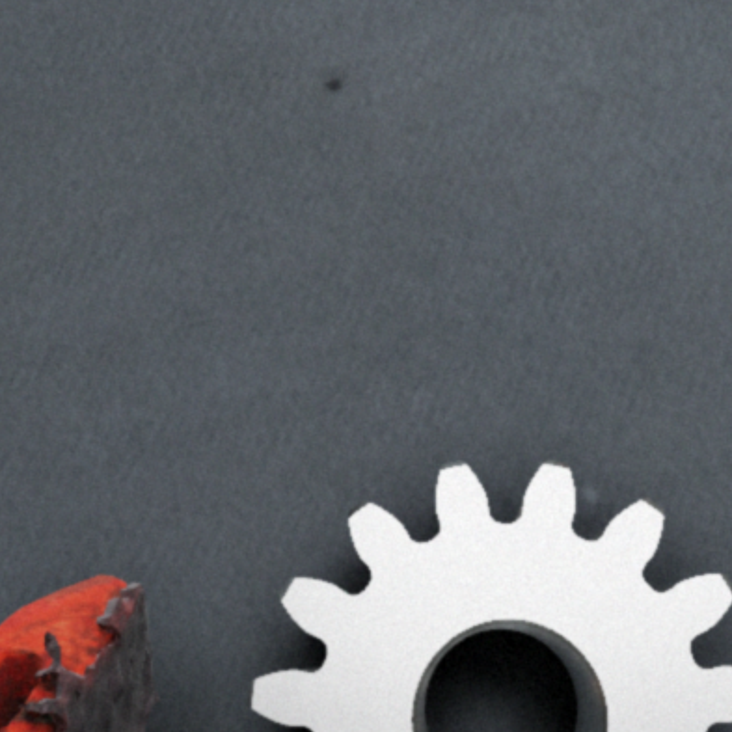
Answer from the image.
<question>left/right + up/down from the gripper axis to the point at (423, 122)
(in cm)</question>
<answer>Left: 1.5cm, up: 2.7cm</answer>
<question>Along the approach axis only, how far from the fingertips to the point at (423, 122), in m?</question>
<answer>About 0.064m</answer>
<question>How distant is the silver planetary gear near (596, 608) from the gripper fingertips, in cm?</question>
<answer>About 1.2cm</answer>
